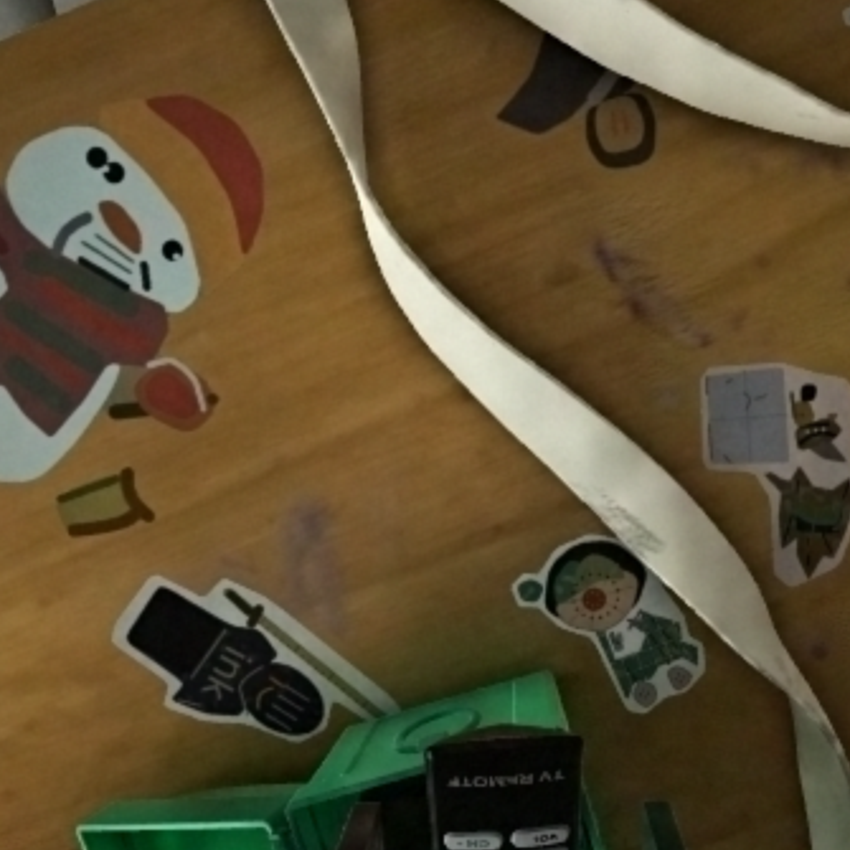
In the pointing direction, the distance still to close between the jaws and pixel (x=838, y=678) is 8.1 centimeters.
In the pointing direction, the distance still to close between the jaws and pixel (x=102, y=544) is 8.1 centimeters.
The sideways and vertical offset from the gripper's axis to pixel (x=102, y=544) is 12.9 centimeters left and 5.0 centimeters up.
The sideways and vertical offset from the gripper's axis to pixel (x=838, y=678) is 10.4 centimeters right and 0.6 centimeters up.
